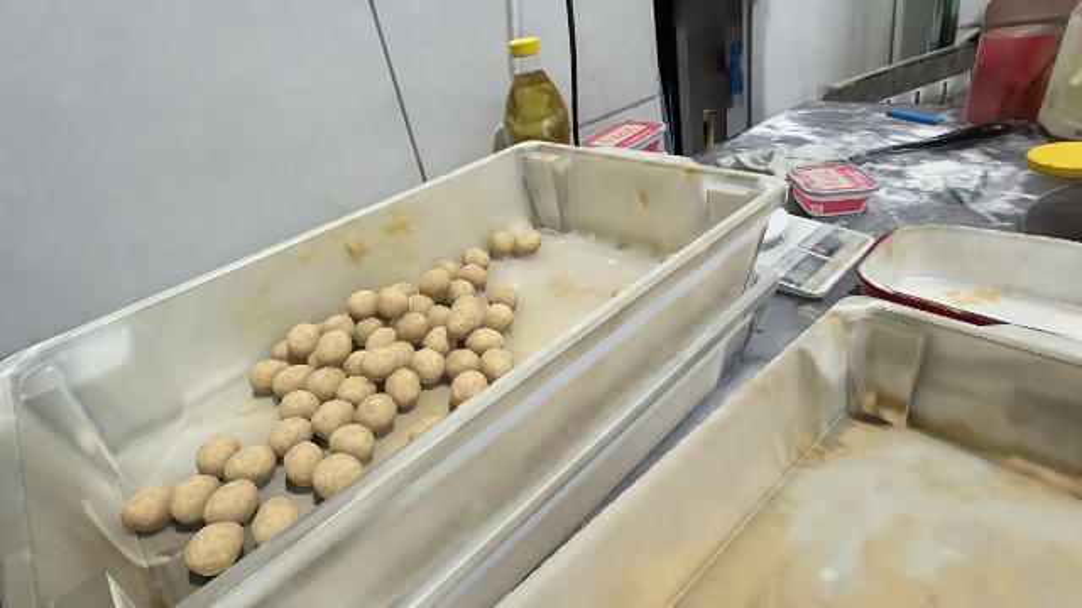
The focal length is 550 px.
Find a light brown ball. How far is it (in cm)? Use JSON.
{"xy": [144, 515], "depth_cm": 32.7}
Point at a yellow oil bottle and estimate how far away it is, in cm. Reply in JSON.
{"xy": [543, 107], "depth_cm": 63.9}
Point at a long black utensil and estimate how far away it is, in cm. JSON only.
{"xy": [1008, 127], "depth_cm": 85.3}
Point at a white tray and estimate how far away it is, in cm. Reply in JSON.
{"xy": [514, 542], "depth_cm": 33.2}
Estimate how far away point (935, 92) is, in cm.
137.6
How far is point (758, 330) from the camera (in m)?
0.554
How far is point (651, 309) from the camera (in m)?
0.358
